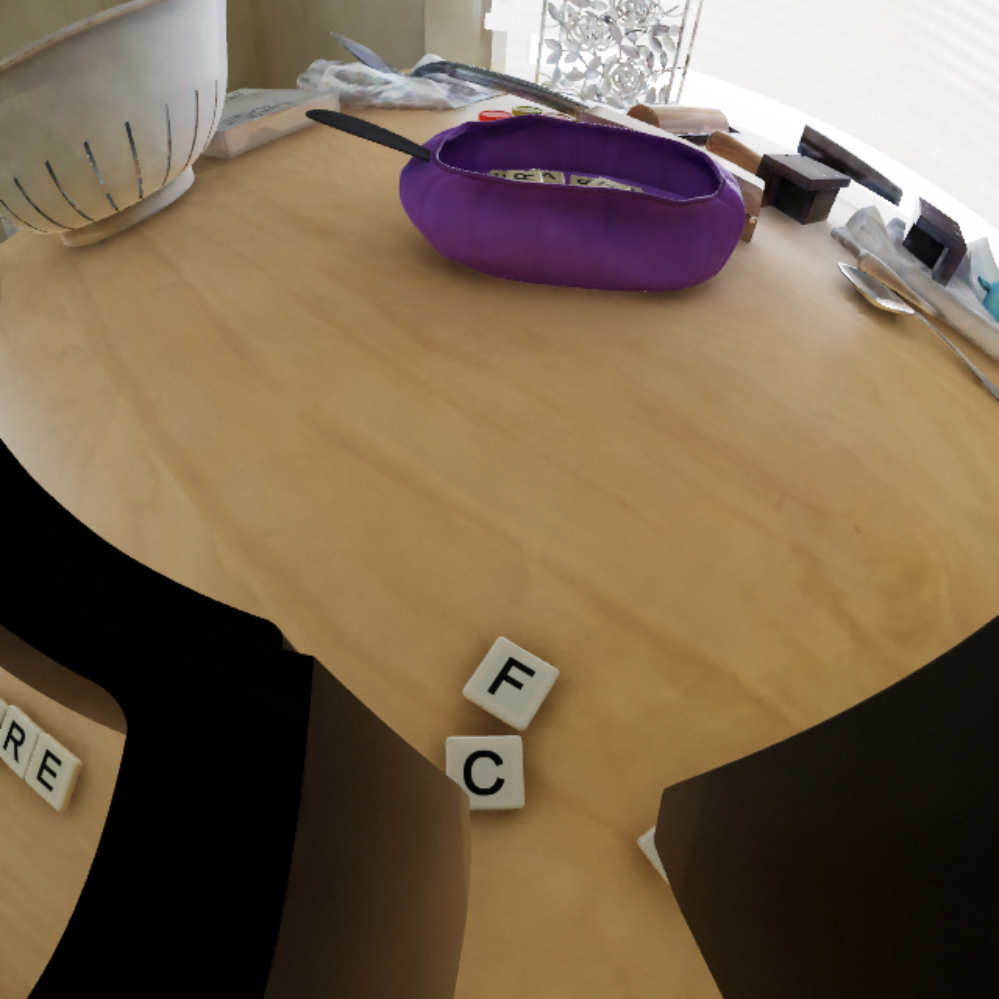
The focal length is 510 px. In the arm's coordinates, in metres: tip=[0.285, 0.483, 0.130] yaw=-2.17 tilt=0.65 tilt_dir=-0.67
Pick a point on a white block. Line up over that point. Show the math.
White block: pixel (520, 682)
Spot straight below the gripper: (528, 808)
Gap right in the image ≈ -0.003 m
Gap up in the image ≈ 0.032 m
Image right, in the arm's axes = (cos(yaw), sin(yaw)) = (cos(-2.17), sin(-2.17)) = (-0.564, -0.826)
Image up, in the arm's axes = (-sin(yaw), cos(yaw)) = (0.826, -0.564)
Move = gap right × image right + gap up × image up = -0.003 × (-0.564, -0.826) + 0.032 × (0.826, -0.564) = (0.028, -0.016) m
Target = tip + move = (0.285, 0.483) + (0.028, -0.016) = (0.313, 0.467) m
Distance to move = √(0.028² + (-0.016)²) = 0.032 m
Lined up to begin with (within 0.02 m)? 0.032 ≥ 0.02, so no
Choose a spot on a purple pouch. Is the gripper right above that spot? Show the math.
Purple pouch: pixel (682, 183)
Spot straight below the gripper: (528, 808)
Gap right in the image ≈ 0.098 m
Gap up in the image ≈ 0.296 m
Image right, in the arm's axes = (cos(yaw), sin(yaw)) = (cos(-2.17), sin(-2.17)) = (-0.564, -0.826)
Image up, in the arm's axes = (-sin(yaw), cos(yaw)) = (0.826, -0.564)
Move = gap right × image right + gap up × image up = 0.098 × (-0.564, -0.826) + 0.296 × (0.826, -0.564) = (0.189, -0.248) m
Target = tip + move = (0.285, 0.483) + (0.189, -0.248) = (0.474, 0.235) m
Distance to move = √(0.189² + (-0.248)²) = 0.312 m
Lined up (within 0.02 m)? 0.312 ≥ 0.02, so no
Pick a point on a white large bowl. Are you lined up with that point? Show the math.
White large bowl: pixel (125, 80)
Spot straight below the gripper: (528, 808)
Gap right in the image ≈ -0.226 m
Gap up in the image ≈ 0.292 m
Image right, in the arm's axes = (cos(yaw), sin(yaw)) = (cos(-2.17), sin(-2.17)) = (-0.564, -0.826)
Image up, in the arm's axes = (-sin(yaw), cos(yaw)) = (0.826, -0.564)
Move = gap right × image right + gap up × image up = -0.226 × (-0.564, -0.826) + 0.292 × (0.826, -0.564) = (0.369, 0.022) m
Target = tip + move = (0.285, 0.483) + (0.369, 0.022) = (0.654, 0.505) m
Distance to move = √(0.369² + 0.022²) = 0.370 m
Lined up (within 0.02 m)? 0.370 ≥ 0.02, so no
